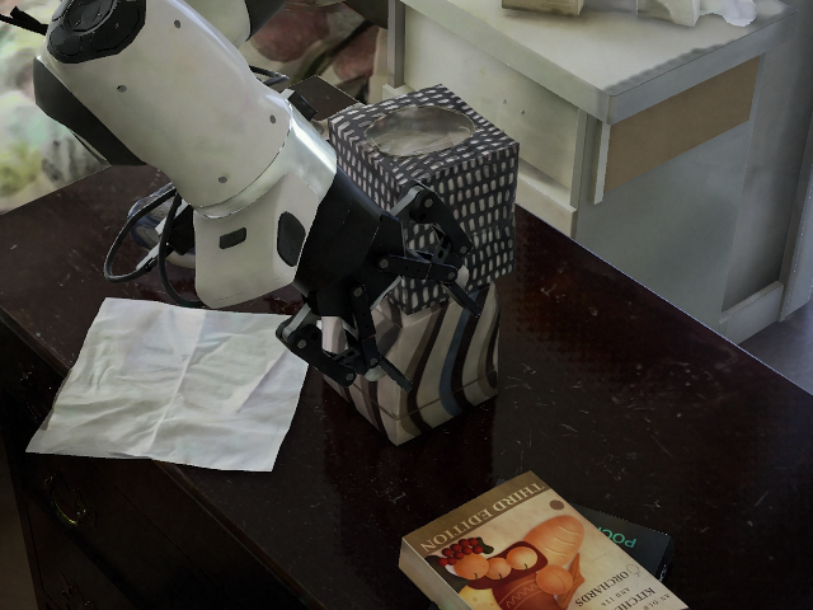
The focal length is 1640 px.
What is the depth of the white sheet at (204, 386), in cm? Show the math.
Physical size: about 20.9 cm
Edges: (67, 374), (299, 395)
Apparent size = sqrt((299 - 67)^2 + (395 - 374)^2) = 233 px
Depth = focal length * physical size / apparent size = 1640 * 20.9 / 233 = 147.1 cm
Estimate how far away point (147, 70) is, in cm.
91.1
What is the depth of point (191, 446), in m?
1.39
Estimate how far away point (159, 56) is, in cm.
91.2
